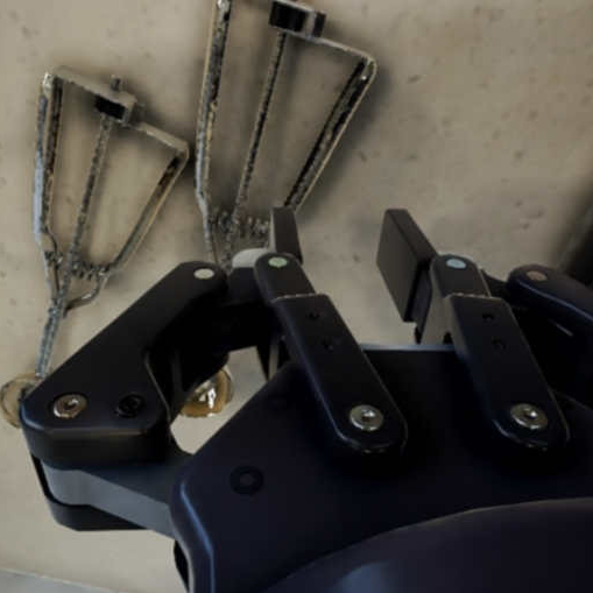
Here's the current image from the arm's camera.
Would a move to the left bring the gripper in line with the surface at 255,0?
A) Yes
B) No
A
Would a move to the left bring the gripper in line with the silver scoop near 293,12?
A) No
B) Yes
B
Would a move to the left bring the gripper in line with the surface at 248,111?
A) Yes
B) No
A
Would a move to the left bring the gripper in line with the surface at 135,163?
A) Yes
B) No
A
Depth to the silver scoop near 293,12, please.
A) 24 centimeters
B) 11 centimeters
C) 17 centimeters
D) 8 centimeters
C
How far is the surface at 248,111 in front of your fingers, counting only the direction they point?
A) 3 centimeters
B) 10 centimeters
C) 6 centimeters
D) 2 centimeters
C
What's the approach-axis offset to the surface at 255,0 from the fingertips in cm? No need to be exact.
5 centimeters
